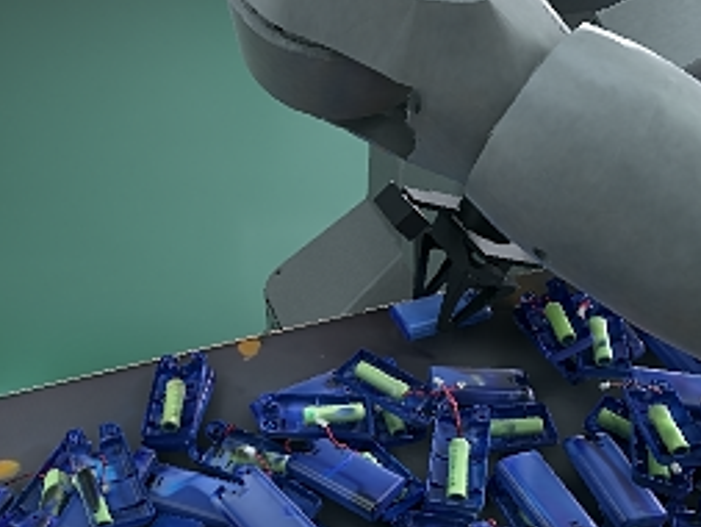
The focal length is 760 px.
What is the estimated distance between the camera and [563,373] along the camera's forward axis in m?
0.665

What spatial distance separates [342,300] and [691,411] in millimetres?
660

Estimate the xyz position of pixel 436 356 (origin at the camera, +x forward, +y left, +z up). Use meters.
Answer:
(0.703, -0.080, -0.088)

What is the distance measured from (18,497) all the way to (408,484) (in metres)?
0.297

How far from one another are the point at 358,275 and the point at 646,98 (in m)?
0.906

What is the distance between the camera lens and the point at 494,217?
1.233 ft

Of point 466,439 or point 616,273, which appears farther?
point 466,439

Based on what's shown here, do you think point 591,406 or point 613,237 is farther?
point 591,406

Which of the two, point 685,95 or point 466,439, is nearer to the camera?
point 685,95

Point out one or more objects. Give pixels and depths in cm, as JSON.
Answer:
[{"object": "blue casing", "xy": [405, 314], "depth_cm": 70.6}]

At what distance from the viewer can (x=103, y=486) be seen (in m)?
0.542

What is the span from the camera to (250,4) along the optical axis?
373mm

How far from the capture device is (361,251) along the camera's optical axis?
4.120ft

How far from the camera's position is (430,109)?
0.360m

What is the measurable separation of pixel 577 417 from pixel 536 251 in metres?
0.329

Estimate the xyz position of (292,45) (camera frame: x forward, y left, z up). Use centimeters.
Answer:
(37.2, 2.7, 10.0)

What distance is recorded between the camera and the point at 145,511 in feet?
1.756

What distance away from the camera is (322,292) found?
1.247 metres
